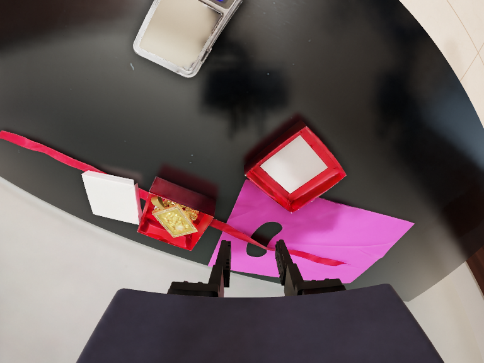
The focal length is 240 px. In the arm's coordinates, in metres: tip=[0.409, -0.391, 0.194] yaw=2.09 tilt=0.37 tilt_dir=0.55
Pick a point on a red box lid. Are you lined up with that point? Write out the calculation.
Red box lid: pixel (272, 169)
Going straight down, the gripper lands at: (248, 175)
Offset right in the picture ~ 0.026 m
Offset up in the picture ~ 0.008 m
Picture right, in the arm's axes = (cos(yaw), sin(yaw)) = (cos(2.09), sin(2.09)) = (-0.496, 0.868)
Picture up, in the arm's axes = (-sin(yaw), cos(yaw)) = (-0.868, -0.496)
Move = offset right * picture right + offset up * picture up = 0.026 * (-0.496, 0.868) + 0.008 * (-0.868, -0.496) = (-0.020, 0.019) m
New position = tip + move = (0.409, -0.391) + (-0.020, 0.019) = (0.389, -0.372) m
Length of the move = sqrt((-0.020)**2 + 0.019**2) = 0.028 m
Lined up (within 0.02 m)? 0.028 >= 0.02, so no
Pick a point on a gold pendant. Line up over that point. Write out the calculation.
Gold pendant: pixel (171, 213)
Going straight down, the gripper lands at: (248, 175)
Offset right in the picture ~ -0.091 m
Offset up in the picture ~ -0.040 m
Picture right, in the arm's axes = (cos(yaw), sin(yaw)) = (cos(2.09), sin(2.09)) = (-0.496, 0.868)
Picture up, in the arm's axes = (-sin(yaw), cos(yaw)) = (-0.868, -0.496)
Move = offset right * picture right + offset up * picture up = -0.091 * (-0.496, 0.868) + (-0.040) * (-0.868, -0.496) = (0.080, -0.059) m
New position = tip + move = (0.409, -0.391) + (0.080, -0.059) = (0.489, -0.450) m
Length of the move = sqrt(0.080**2 + (-0.059)**2) = 0.099 m
Lined up already (within 0.02 m)? 0.099 >= 0.02, so no
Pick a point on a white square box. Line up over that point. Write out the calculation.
White square box: pixel (101, 189)
Going straight down, the gripper lands at: (248, 175)
Offset right in the picture ~ -0.180 m
Offset up in the picture ~ -0.010 m
Picture right, in the arm's axes = (cos(yaw), sin(yaw)) = (cos(2.09), sin(2.09)) = (-0.496, 0.868)
Picture up, in the arm's axes = (-sin(yaw), cos(yaw)) = (-0.868, -0.496)
Move = offset right * picture right + offset up * picture up = -0.180 * (-0.496, 0.868) + (-0.010) * (-0.868, -0.496) = (0.098, -0.151) m
New position = tip + move = (0.409, -0.391) + (0.098, -0.151) = (0.507, -0.542) m
Length of the move = sqrt(0.098**2 + (-0.151)**2) = 0.180 m
Lined up already (within 0.02 m)? 0.180 >= 0.02, so no
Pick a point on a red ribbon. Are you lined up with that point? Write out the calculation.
Red ribbon: pixel (16, 139)
Going straight down, the gripper lands at: (248, 175)
Offset right in the picture ~ -0.315 m
Offset up in the picture ~ 0.068 m
Picture right, in the arm's axes = (cos(yaw), sin(yaw)) = (cos(2.09), sin(2.09)) = (-0.496, 0.868)
Picture up, in the arm's axes = (-sin(yaw), cos(yaw)) = (-0.868, -0.496)
Move = offset right * picture right + offset up * picture up = -0.315 * (-0.496, 0.868) + 0.068 * (-0.868, -0.496) = (0.097, -0.307) m
New position = tip + move = (0.409, -0.391) + (0.097, -0.307) = (0.506, -0.698) m
Length of the move = sqrt(0.097**2 + (-0.307)**2) = 0.322 m
Lined up (within 0.02 m)? 0.322 >= 0.02, so no
